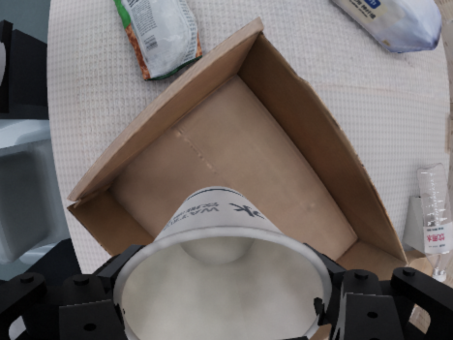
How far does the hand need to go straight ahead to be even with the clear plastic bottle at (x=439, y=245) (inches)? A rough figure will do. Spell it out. Five inches
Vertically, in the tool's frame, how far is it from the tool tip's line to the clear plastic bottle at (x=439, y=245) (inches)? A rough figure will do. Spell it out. Down: three inches
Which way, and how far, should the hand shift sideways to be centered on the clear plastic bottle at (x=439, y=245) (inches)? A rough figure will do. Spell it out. Right: fifteen inches
